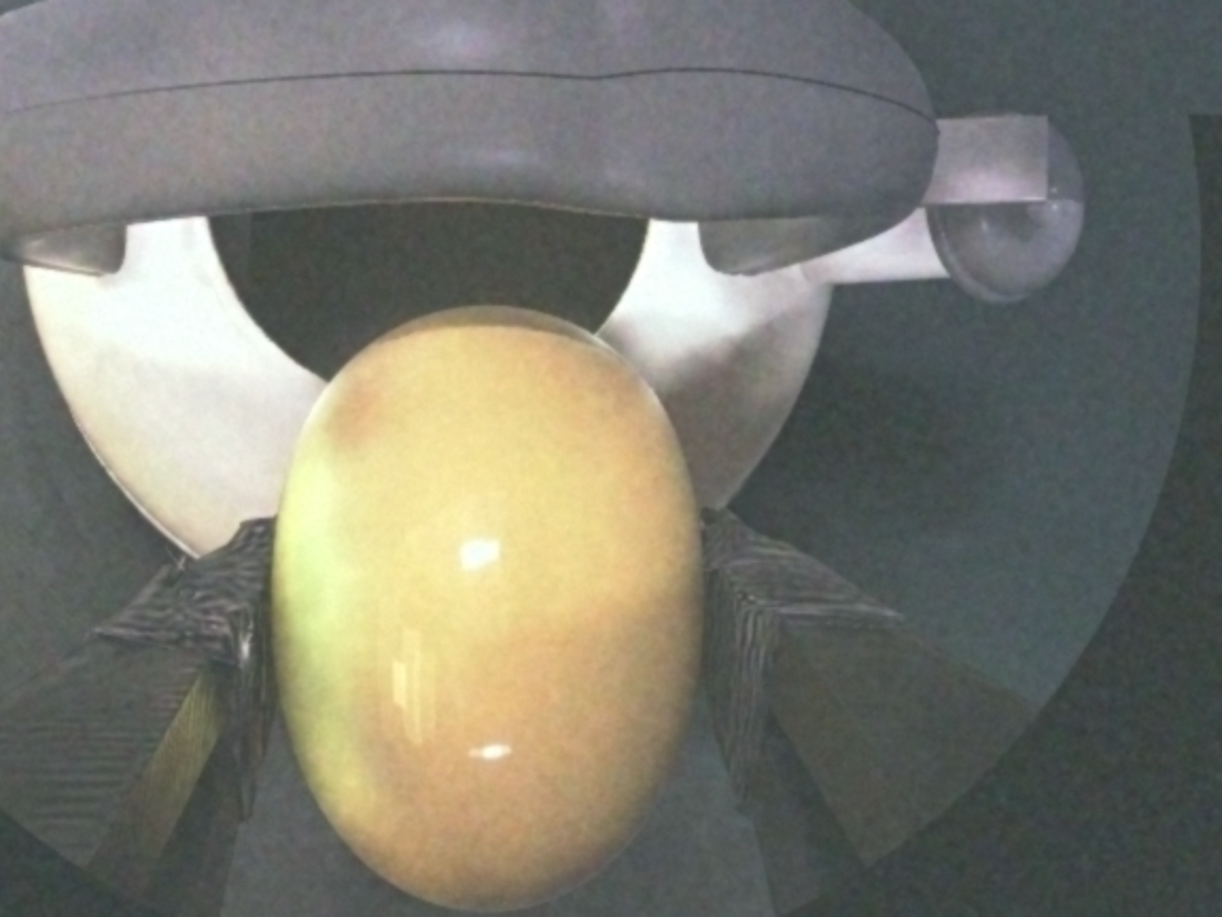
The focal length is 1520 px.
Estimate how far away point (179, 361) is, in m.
0.185
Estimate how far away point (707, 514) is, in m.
0.155
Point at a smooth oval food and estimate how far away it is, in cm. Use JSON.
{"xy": [478, 648], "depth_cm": 12.9}
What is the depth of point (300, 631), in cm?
13.8
